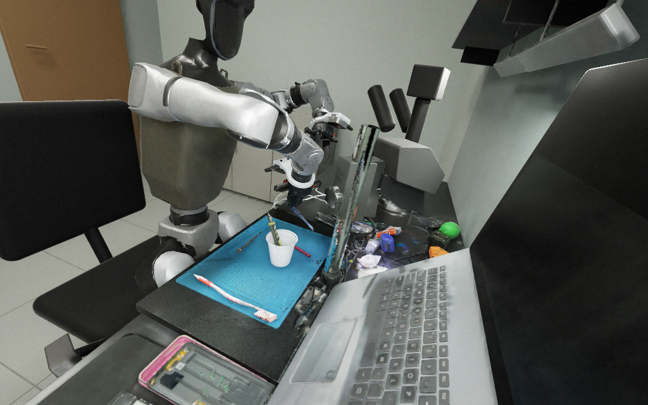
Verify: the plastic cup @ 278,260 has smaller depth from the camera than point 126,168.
yes
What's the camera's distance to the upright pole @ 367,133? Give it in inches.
17.2 inches
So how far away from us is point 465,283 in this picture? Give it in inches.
13.8 inches
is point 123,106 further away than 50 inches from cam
no
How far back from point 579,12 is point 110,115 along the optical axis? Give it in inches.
15.4 inches
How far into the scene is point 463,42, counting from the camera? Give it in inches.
41.4 inches
